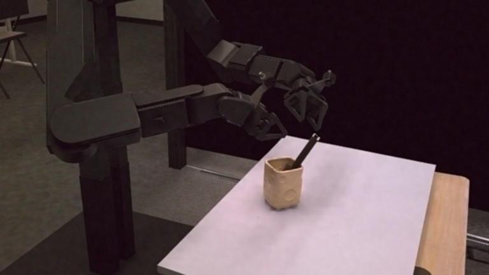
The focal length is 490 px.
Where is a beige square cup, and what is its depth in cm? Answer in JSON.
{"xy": [283, 194], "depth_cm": 123.2}
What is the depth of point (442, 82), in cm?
218.6
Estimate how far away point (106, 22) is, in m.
1.36
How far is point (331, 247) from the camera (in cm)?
110.9
